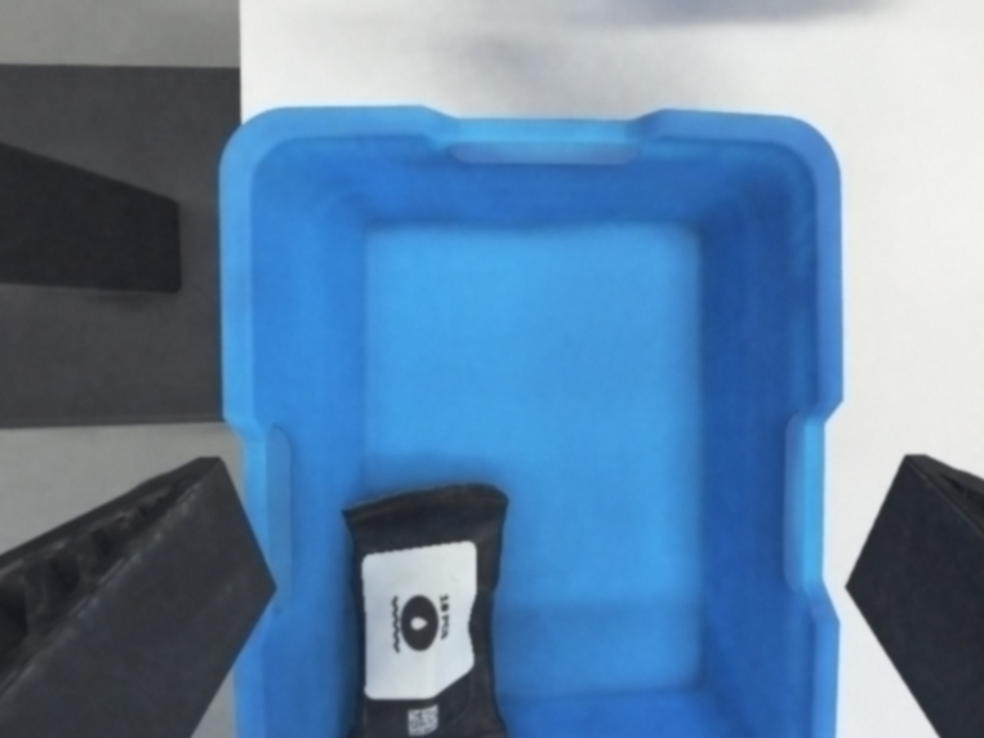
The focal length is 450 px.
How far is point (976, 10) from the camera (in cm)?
26.0
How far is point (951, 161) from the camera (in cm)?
26.2
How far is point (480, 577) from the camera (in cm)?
22.0
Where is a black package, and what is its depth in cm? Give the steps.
Position in the image: (395, 585)
Edges: (354, 612), (493, 612)
Span in the image = 493 - 354 = 139 px
True span ≈ 6.7 cm
Depth = focal length * true span / span in the image = 450 * 6.7 / 139 = 21.7 cm
